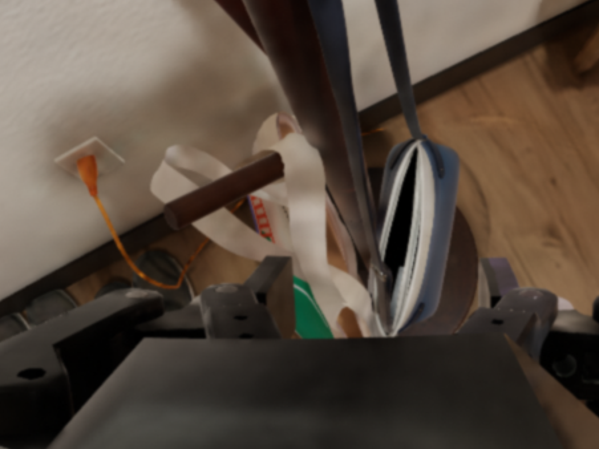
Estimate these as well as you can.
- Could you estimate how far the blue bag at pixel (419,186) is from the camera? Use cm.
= 71.8
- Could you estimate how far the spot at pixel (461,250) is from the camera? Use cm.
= 133.8
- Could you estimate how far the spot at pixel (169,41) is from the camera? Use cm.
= 82.1
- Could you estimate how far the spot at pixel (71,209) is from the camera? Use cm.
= 112.5
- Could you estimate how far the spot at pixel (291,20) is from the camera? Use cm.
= 29.4
